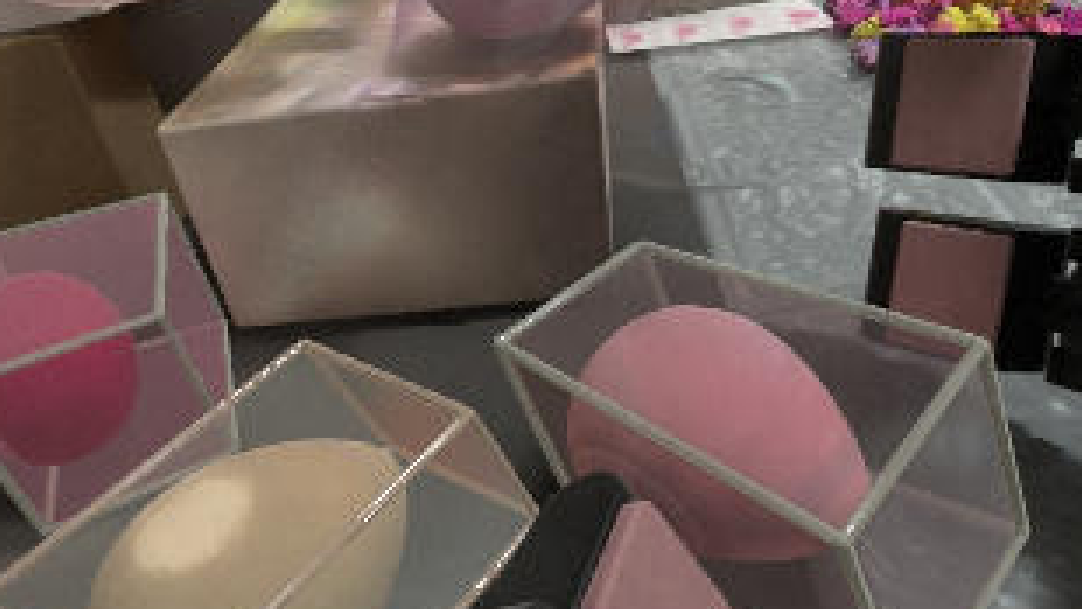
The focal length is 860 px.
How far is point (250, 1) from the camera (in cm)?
35.1
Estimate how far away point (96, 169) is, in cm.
26.4
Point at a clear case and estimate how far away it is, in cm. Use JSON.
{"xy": [765, 470], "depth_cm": 12.2}
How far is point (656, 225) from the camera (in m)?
0.258
